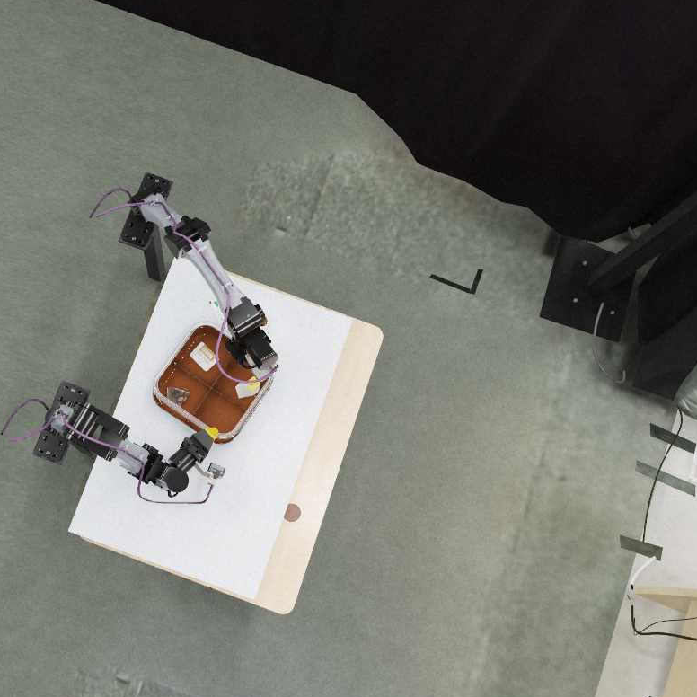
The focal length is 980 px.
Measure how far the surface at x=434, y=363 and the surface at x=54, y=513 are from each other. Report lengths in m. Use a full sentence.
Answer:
The 3D distance between the surface at x=434, y=363 and the surface at x=54, y=513 comes to 1.33 m.
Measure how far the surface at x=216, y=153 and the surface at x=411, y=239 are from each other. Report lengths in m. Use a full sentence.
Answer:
The 3D distance between the surface at x=216, y=153 and the surface at x=411, y=239 comes to 0.73 m.
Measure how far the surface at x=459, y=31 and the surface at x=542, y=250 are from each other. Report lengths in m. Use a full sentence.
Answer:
The 3D distance between the surface at x=459, y=31 and the surface at x=542, y=250 comes to 0.94 m.
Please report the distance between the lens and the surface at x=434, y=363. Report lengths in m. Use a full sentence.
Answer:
From the lens, the surface at x=434, y=363 is about 3.30 m away.
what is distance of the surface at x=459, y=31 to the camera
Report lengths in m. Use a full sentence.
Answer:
The surface at x=459, y=31 has a depth from the camera of 2.75 m.
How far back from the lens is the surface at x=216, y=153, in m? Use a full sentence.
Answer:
Seen from the camera, the surface at x=216, y=153 lies at a depth of 3.36 m.
